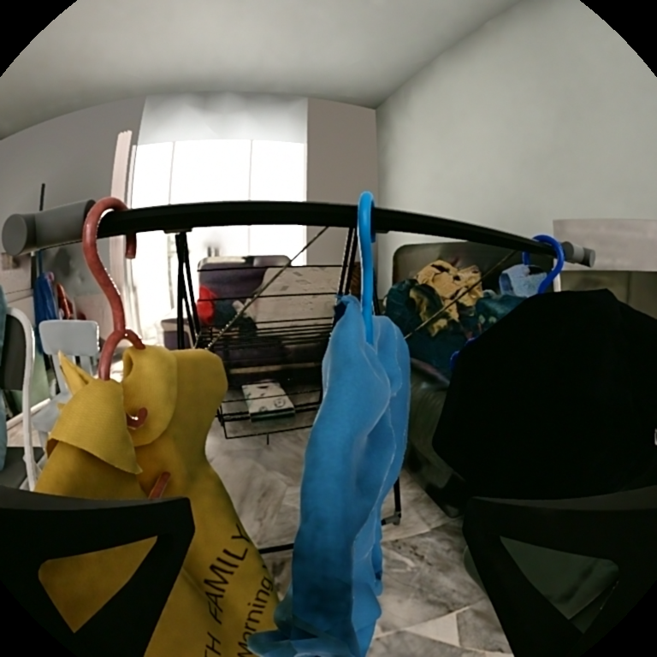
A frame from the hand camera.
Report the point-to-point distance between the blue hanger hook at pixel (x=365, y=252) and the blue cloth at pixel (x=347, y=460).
122 millimetres.
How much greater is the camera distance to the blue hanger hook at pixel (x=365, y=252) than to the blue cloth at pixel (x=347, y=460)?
78 millimetres.
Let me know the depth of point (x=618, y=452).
171 millimetres.
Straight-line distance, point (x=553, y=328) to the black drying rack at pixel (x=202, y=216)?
305 millimetres.
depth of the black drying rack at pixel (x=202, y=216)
139 millimetres.
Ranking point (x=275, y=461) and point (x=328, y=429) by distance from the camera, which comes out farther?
Point (x=275, y=461).
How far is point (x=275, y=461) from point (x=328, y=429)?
1161 millimetres.
